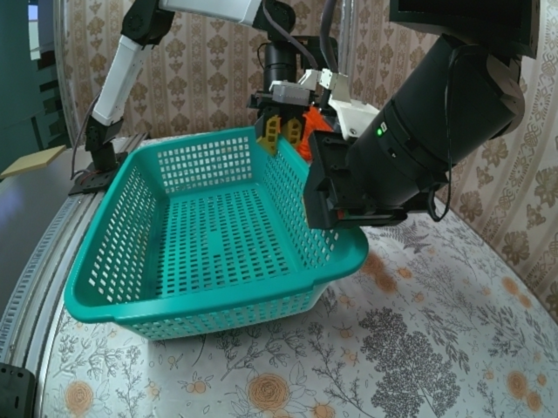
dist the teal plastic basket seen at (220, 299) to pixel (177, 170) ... 13 in
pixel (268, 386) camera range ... 8 in
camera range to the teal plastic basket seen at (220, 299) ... 6 in
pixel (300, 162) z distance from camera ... 12 in
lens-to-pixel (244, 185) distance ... 19 in
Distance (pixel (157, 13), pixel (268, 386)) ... 23 in
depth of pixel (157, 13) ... 13 in
